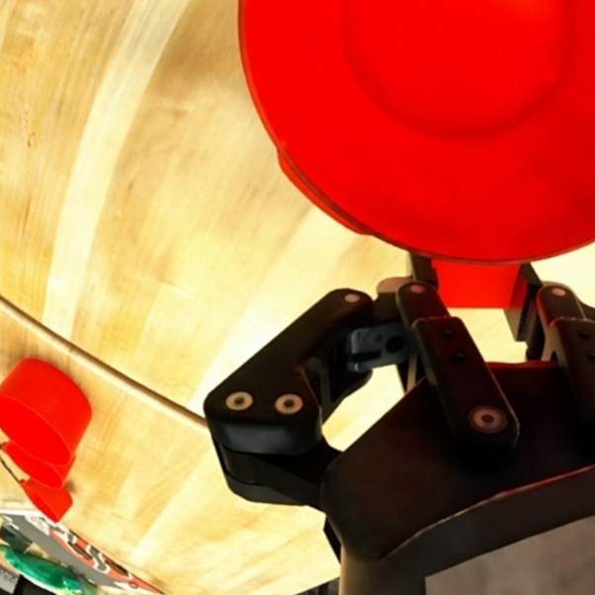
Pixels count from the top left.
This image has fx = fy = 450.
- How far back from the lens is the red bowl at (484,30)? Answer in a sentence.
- Along the camera's viewing axis, the red bowl at (484,30) is 14.9 centimeters out.
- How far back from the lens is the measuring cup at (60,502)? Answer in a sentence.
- The camera is separated from the measuring cup at (60,502) by 44.2 centimeters.
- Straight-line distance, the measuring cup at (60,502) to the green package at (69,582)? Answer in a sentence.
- The green package at (69,582) lies at a distance from the measuring cup at (60,502) of about 44.5 centimeters.
